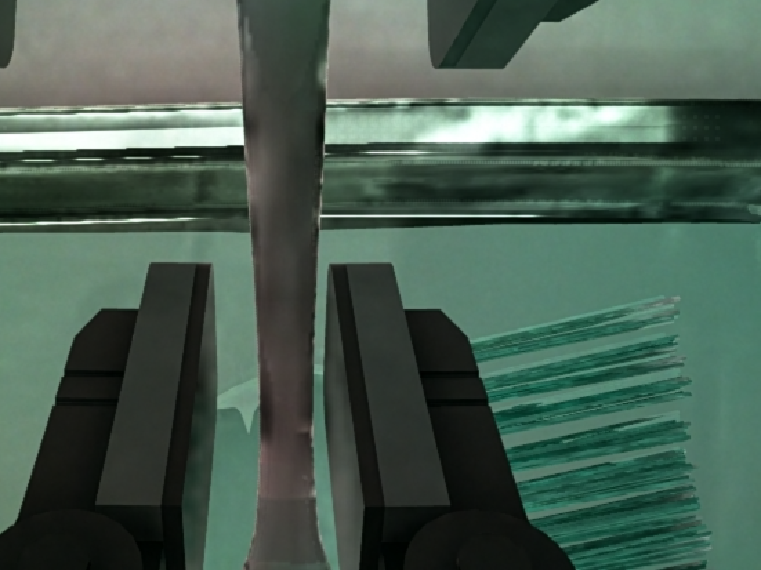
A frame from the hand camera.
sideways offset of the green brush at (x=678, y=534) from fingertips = 0.081 m right.
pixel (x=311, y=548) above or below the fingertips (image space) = Below.
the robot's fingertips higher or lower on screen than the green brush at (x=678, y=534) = Higher.
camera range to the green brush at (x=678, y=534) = 0.184 m.
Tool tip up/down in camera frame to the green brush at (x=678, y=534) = Down.
